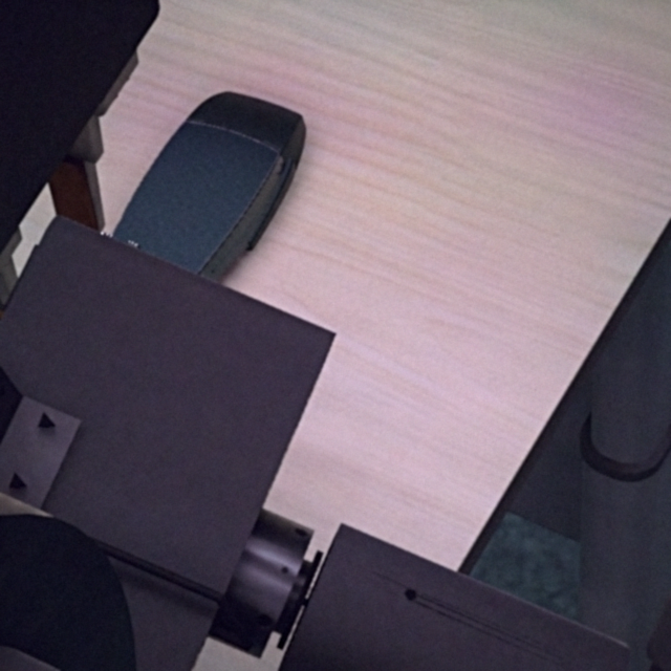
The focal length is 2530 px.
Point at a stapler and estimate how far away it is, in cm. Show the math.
Pixel: (195, 223)
Edges: (163, 146), (270, 222)
Size in the image = √((270 - 163)² + (222 - 146)²) = 131 px
Real size ≈ 5.1 cm
Distance from the camera = focal length · real size / size in the image = 2530 · 5.1 / 131 = 98.5 cm
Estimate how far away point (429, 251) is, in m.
0.942
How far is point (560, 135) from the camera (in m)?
0.971
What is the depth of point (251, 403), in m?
0.666
